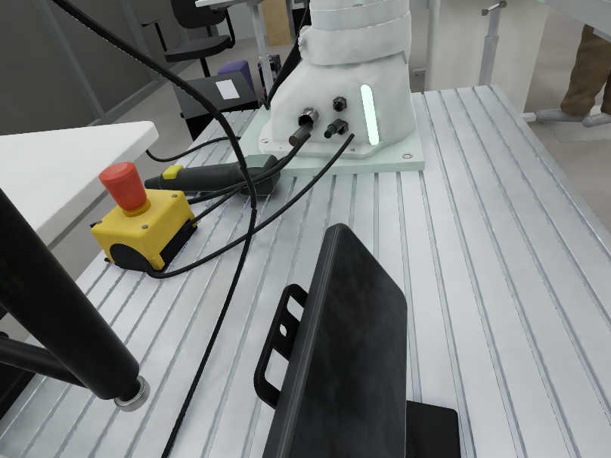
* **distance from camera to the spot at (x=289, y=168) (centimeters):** 44.5
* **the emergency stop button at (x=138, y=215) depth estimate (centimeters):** 33.7
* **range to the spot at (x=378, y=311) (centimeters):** 18.2
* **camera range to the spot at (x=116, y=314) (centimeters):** 31.6
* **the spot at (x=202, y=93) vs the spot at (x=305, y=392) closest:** spot at (x=305, y=392)
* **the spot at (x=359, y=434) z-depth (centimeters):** 13.6
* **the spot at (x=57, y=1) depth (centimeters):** 11.8
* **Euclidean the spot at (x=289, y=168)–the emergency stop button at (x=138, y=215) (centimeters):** 19.1
